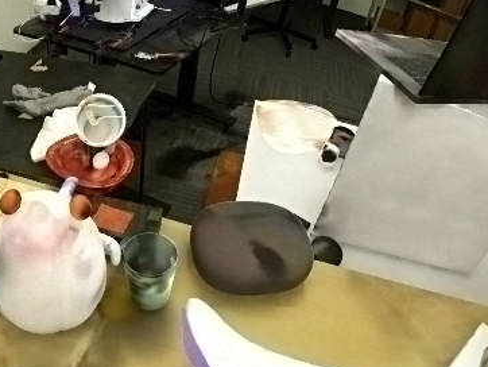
how wide would u say the dark case at [267, 259] is
a) 199 millimeters b) 55 millimeters c) 104 millimeters
a
Is the cup at [144, 284]'s width under 110 millimeters?
a) Yes b) No
a
What distance is there between the dark case at [267, 259] and the cup at [144, 284]?
a) 197 millimeters b) 363 millimeters c) 107 millimeters
a
What distance is there between the grey towel at [28, 101] and the white box at [401, 192]?
a) 860 millimeters b) 581 millimeters c) 1275 millimeters
a
